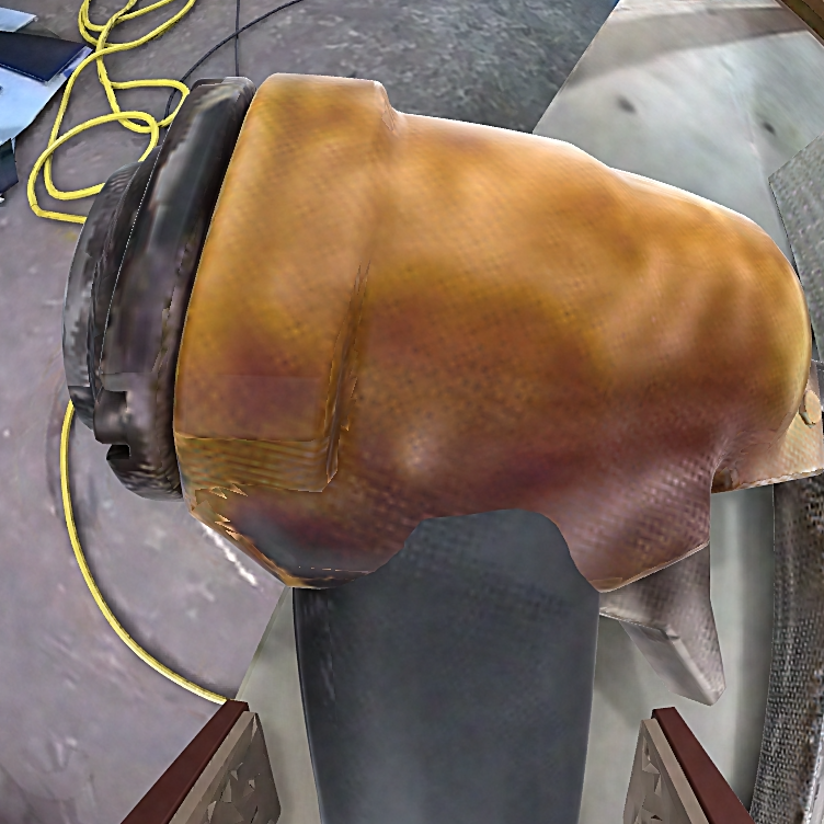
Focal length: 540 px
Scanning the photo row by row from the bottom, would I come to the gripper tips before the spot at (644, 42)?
yes
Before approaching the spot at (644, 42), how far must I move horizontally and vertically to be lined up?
7.3 cm right and 20.1 cm up
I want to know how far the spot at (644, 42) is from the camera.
16.9 cm
